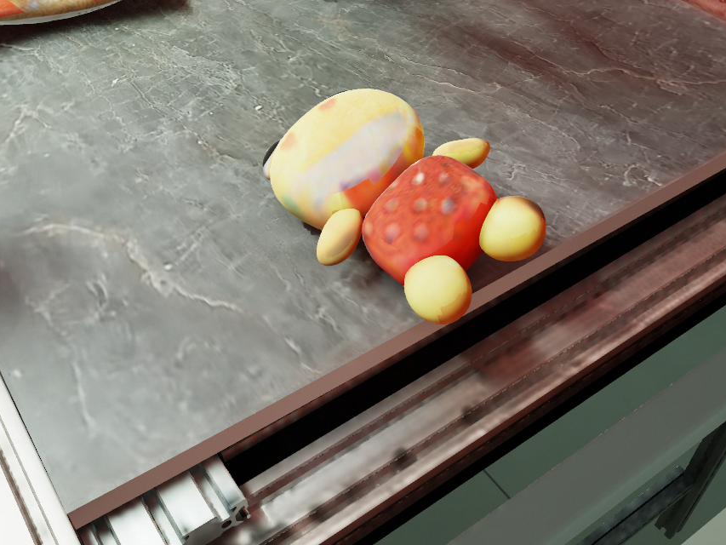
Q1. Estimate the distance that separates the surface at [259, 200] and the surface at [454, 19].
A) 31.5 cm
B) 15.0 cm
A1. A

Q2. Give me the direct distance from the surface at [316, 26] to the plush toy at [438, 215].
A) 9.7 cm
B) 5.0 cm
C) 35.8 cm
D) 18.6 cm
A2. C

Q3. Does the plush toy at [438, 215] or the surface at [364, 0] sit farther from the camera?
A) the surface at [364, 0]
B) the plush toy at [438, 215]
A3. A

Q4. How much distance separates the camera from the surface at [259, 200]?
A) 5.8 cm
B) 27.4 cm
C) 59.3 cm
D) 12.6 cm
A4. C

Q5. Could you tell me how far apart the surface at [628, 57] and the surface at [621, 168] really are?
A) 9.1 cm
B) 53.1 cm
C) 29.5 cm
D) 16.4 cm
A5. D

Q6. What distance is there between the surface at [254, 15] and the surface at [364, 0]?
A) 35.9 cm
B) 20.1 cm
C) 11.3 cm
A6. C

